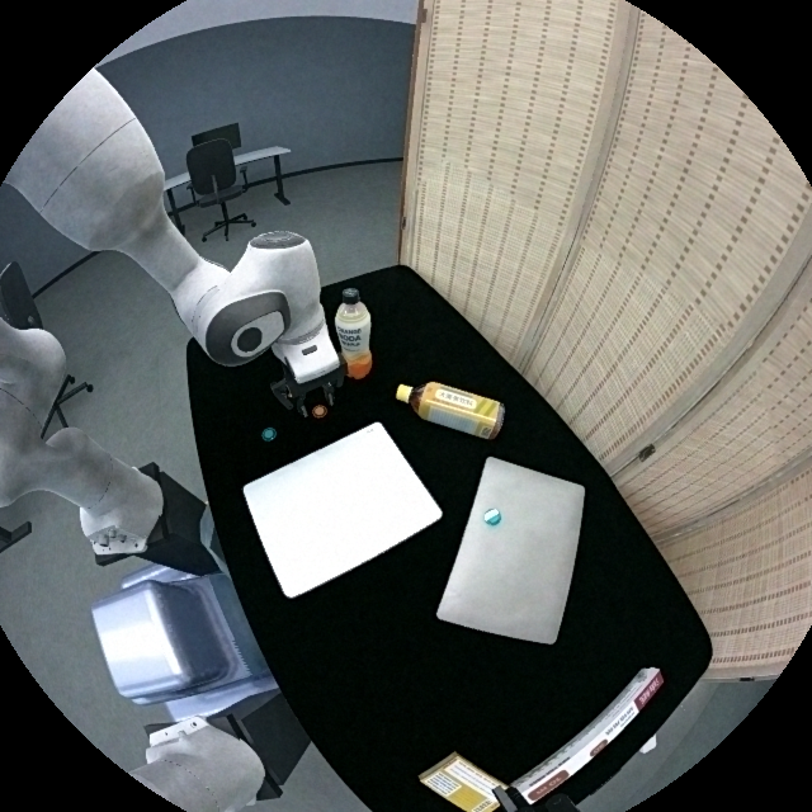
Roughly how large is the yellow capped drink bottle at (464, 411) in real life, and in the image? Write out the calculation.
Real size ≈ 18.5 cm
Opposite edges: (408, 394), (502, 423)
Size in pixels = sqrt((502 - 408)^2 + (423 - 394)^2) = 98 px
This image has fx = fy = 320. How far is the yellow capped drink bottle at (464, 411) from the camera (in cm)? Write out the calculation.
Depth = focal length * real size / size in pixels = 320 * 18.5 / 98 = 60.4 cm
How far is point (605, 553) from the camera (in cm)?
47.2
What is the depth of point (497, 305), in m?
0.897
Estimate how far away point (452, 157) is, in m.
0.637
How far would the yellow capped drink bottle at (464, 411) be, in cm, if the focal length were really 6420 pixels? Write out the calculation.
Depth = focal length * real size / size in pixels = 6420 * 18.5 / 98 = 1211.9 cm
